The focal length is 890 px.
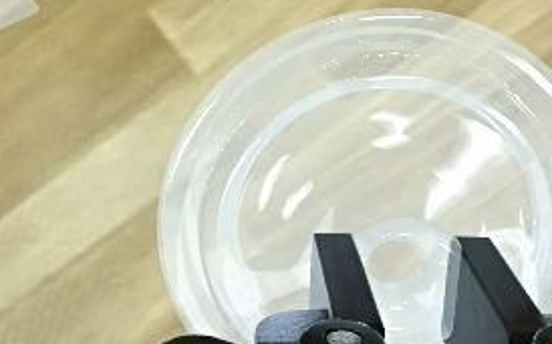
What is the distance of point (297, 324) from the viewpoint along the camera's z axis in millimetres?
137

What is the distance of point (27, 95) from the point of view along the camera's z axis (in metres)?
0.297

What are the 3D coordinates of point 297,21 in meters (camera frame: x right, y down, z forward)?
(0.007, -0.049, 0.292)

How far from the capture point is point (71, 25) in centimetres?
29.0

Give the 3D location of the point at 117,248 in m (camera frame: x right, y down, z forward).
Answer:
(-0.056, 0.027, 0.317)

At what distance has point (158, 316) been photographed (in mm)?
326

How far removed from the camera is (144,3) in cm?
28.8

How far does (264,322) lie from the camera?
137 millimetres

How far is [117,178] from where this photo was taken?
1.010 feet

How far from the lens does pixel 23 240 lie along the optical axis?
314 mm

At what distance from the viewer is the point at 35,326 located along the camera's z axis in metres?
0.326

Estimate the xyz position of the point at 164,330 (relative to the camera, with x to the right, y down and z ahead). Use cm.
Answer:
(-4.1, 5.8, 32.8)
